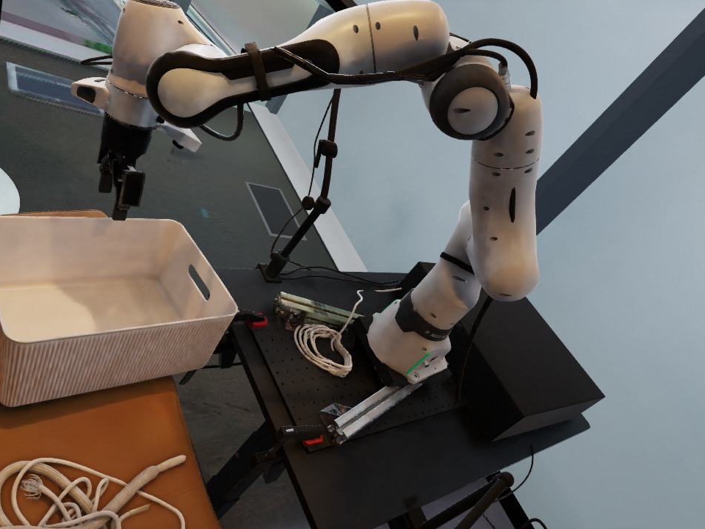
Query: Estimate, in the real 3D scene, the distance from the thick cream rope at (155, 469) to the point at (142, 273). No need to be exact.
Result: The actual distance between the thick cream rope at (155, 469) and the point at (142, 273) is close to 17 inches.
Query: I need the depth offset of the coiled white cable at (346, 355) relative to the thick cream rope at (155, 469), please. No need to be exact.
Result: The coiled white cable at (346, 355) is more remote from the camera than the thick cream rope at (155, 469) by 12 inches.
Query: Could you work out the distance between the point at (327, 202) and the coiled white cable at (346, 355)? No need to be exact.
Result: Measured point to point, the point at (327, 202) and the coiled white cable at (346, 355) are 13 inches apart.
